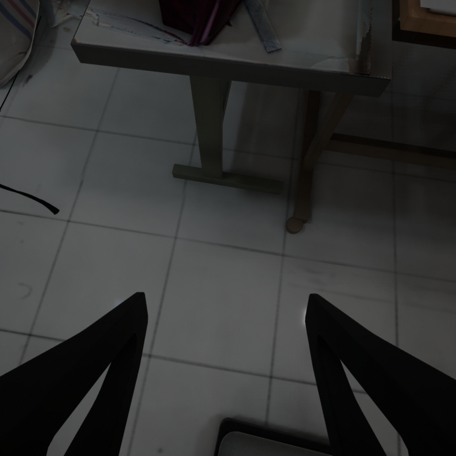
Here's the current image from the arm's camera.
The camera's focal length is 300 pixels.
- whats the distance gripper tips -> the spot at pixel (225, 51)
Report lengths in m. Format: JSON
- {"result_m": 0.448}
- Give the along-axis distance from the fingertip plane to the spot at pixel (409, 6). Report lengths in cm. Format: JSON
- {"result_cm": 33.9}
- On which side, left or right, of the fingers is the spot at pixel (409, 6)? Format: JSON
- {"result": "right"}
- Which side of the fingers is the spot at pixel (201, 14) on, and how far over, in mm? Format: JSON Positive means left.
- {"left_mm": 34}
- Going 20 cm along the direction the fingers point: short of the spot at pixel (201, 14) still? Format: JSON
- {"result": true}
